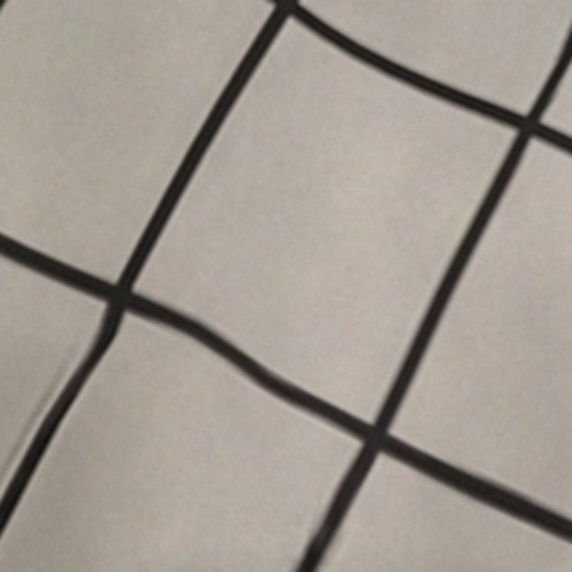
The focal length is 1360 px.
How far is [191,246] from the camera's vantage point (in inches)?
7.03

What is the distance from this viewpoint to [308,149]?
0.18 metres

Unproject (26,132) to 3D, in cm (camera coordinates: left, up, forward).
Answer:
(3.5, 2.1, 19.0)

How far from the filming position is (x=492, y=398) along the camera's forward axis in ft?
0.57

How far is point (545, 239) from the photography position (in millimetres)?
181

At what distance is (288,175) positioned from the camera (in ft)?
0.60

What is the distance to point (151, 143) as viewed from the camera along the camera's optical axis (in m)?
0.18

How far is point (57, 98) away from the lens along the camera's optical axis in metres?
0.19

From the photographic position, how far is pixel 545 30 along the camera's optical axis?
191mm

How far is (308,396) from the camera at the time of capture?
17.5cm

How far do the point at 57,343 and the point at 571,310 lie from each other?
2.64 inches

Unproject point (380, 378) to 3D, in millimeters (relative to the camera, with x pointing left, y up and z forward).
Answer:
(-12, -12, 178)

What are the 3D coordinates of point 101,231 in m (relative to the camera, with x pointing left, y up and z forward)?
(0.024, 0.007, 0.182)
